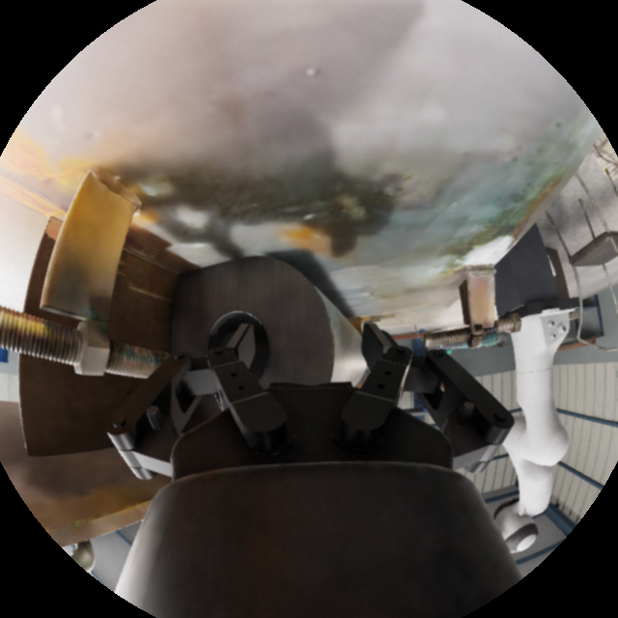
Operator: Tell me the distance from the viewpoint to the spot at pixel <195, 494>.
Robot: 22 millimetres
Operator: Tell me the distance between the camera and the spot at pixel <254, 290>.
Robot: 170 millimetres
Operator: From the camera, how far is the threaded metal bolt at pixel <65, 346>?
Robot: 58 millimetres
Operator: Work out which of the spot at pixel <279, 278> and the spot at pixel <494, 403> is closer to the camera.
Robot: the spot at pixel <494, 403>
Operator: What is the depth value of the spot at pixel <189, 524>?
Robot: 17 millimetres
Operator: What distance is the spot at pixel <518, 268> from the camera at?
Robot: 411 millimetres
